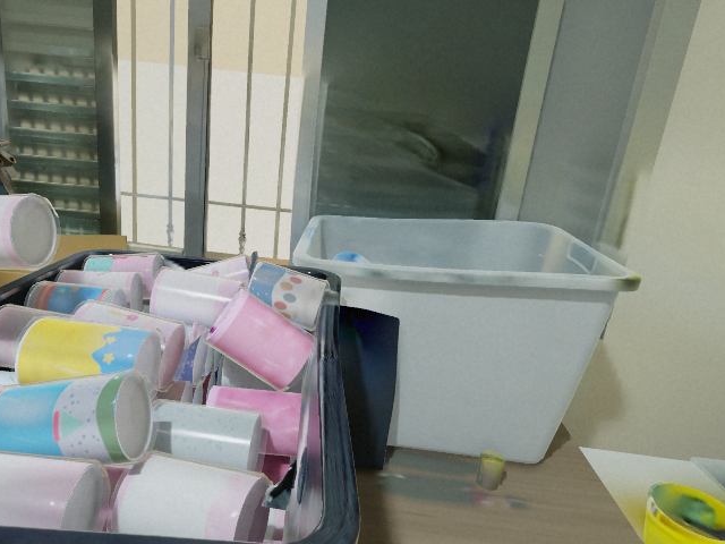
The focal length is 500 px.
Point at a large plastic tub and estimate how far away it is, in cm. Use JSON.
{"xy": [501, 299], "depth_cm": 85.5}
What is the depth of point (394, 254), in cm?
123.8
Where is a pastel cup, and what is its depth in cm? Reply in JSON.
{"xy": [32, 223], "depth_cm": 47.3}
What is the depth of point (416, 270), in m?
0.830
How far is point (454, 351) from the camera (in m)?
0.900
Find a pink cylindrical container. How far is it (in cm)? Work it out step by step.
Pixel: (252, 323)
Opposite edges: (244, 368), (280, 314)
Span in the image = √((280 - 244)² + (368 - 314)²) = 65 px
Real span ≈ 7.1 cm
Distance = focal length × real span / span in the image = 500 × 7.1 / 65 = 54.6 cm
